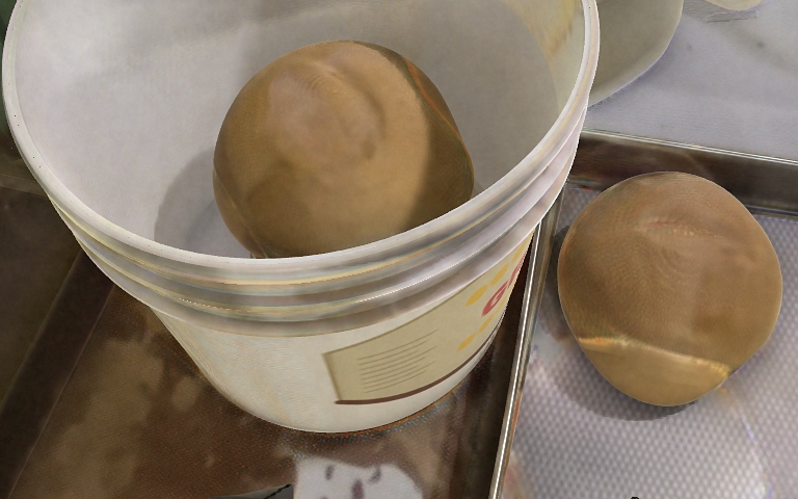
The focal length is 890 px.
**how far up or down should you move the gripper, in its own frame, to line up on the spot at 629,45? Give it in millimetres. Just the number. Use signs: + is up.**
173

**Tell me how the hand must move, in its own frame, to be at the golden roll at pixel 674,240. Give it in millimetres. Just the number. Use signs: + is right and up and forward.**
[99, 65, 174]

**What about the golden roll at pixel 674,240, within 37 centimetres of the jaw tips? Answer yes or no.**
yes

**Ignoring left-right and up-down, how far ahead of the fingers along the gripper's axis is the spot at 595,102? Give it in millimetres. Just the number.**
298

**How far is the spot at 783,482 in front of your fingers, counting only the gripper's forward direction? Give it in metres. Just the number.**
0.182

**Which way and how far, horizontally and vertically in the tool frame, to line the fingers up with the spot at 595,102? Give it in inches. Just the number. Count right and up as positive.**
[3.3, 5.7]

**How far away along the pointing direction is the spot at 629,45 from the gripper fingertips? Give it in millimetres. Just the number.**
278

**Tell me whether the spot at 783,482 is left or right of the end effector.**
right

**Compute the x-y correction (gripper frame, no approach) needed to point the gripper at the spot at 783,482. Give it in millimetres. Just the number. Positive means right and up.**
[152, -47]

